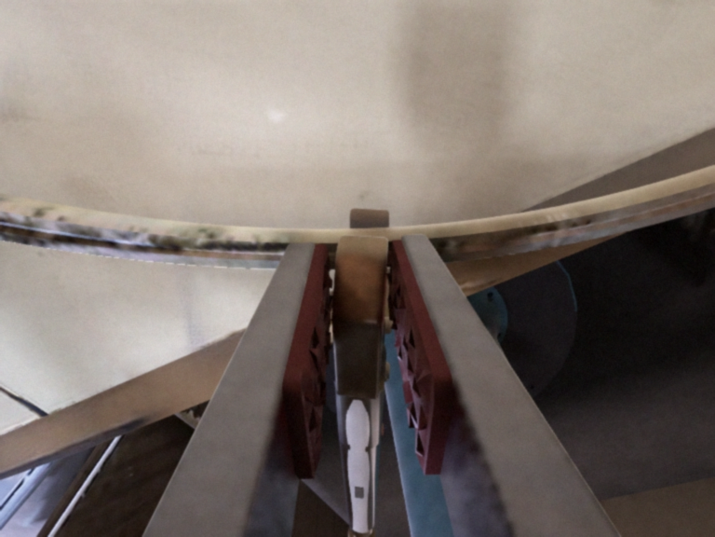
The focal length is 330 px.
Of the locking pliers at x=362, y=255 and the spot at x=172, y=336, which sits deeper in the scene? -> The spot at x=172, y=336.
Determine the distance from the spot at x=172, y=336 to the spot at x=597, y=392. In meters, please. -> 1.297 m.
Checking: how far is the spot at x=313, y=495 from my camera right now (meters)? -> 1.272 m.
How far is the spot at x=632, y=403 to the locking pliers at x=362, y=255 (meters)? -> 1.436 m.
